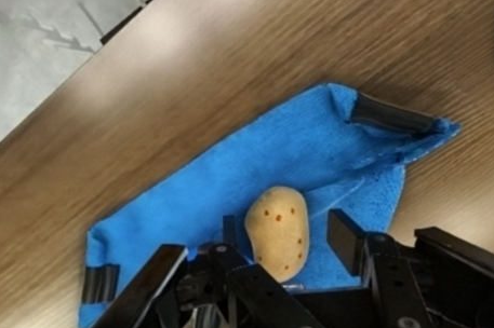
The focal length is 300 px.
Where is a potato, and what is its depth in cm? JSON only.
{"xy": [283, 227], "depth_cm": 16.5}
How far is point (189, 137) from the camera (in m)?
0.185
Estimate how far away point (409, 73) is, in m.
0.179
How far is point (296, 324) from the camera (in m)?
0.074
